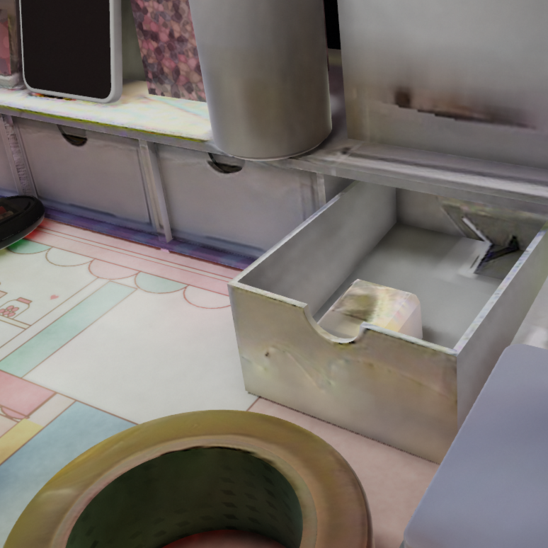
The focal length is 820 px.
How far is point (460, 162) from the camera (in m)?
0.389
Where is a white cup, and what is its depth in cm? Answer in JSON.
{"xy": [256, 6], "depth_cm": 36.5}
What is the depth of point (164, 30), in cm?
47.6
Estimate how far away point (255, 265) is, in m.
0.362
